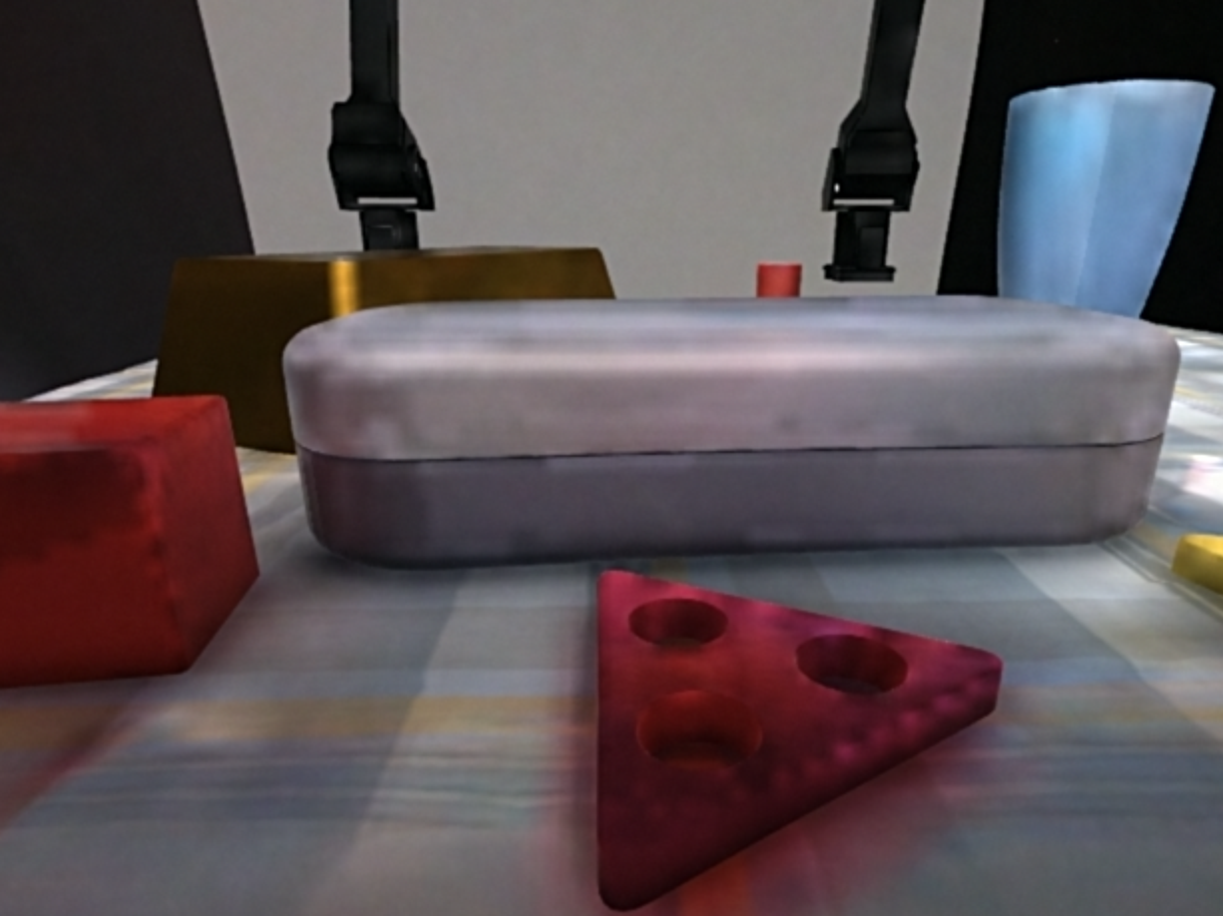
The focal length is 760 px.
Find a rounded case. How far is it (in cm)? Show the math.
Position in the image: (822, 428)
Edges: (295, 440), (1168, 414)
Span in pixels = √((1168 − 295)² + (440 − 414)²) = 873 px
True span ≈ 14.2 cm
Distance = focal length × true span / span in pixels = 760 × 14.2 / 873 = 12.4 cm
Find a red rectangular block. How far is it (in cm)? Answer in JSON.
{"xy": [56, 515], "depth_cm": 8.7}
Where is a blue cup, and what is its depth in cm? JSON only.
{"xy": [1066, 214], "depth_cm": 32.0}
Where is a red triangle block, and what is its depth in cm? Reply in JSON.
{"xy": [759, 667], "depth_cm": 8.6}
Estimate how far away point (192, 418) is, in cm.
10.2
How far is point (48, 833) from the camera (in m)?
0.071
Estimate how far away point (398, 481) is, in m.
0.117
